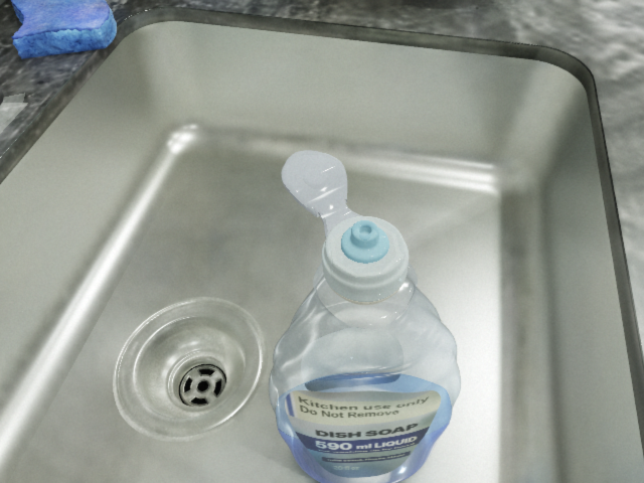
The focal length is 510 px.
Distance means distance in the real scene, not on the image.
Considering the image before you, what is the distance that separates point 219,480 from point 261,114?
13.70 inches

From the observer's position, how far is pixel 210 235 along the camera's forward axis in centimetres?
48.7

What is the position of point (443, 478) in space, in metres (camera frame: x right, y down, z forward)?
(0.083, 0.162, 0.348)

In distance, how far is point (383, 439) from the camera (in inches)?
11.32

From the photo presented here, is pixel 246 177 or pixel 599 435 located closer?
pixel 599 435

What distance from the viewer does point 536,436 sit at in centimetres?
35.2

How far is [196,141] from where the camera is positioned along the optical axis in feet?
1.837

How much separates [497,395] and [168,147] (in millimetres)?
401

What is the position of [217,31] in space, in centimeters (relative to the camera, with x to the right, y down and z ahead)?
(-9.6, -19.4, 47.7)

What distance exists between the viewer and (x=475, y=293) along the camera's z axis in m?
0.438

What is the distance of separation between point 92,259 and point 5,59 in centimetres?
17.3

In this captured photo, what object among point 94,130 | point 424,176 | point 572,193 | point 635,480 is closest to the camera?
point 635,480

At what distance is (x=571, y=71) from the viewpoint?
41.3 centimetres

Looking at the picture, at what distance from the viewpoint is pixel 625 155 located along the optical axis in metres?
0.335

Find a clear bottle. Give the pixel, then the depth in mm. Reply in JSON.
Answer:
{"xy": [390, 410], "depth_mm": 256}

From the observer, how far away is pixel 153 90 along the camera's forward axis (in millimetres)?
512

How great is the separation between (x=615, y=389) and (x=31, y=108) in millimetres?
421

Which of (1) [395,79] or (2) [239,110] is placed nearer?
(1) [395,79]
